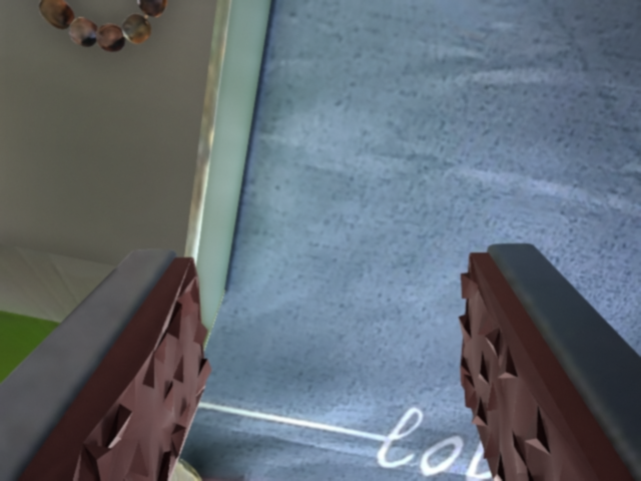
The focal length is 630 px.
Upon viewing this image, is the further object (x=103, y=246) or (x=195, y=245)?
(x=103, y=246)

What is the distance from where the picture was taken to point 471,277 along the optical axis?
0.220ft

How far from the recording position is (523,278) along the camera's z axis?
0.061 metres

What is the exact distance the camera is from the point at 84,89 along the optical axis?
6.99 inches

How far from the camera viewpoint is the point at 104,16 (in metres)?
0.171

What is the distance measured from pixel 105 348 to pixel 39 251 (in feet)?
0.530

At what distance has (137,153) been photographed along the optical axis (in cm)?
18.3

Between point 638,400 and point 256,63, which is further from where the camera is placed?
point 256,63

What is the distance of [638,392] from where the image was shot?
0.042 m

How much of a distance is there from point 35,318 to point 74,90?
6.5cm

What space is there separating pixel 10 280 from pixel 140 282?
0.431 ft

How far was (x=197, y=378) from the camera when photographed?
0.071 meters

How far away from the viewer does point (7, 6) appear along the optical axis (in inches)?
6.73

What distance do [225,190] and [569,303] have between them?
4.02 inches

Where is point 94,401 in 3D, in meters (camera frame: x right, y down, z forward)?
(-0.016, 0.011, 0.044)

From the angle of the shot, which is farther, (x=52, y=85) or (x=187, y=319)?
(x=52, y=85)

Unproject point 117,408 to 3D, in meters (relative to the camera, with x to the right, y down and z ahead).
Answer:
(-0.015, 0.013, 0.047)
